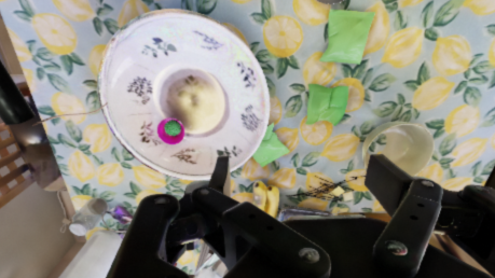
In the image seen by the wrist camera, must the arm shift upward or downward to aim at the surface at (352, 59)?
up
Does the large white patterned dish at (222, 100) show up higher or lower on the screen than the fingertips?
higher
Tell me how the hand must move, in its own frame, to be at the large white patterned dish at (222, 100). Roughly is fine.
left by 9 cm, then down by 5 cm, then forward by 42 cm
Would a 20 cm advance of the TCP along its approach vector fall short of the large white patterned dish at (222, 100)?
yes
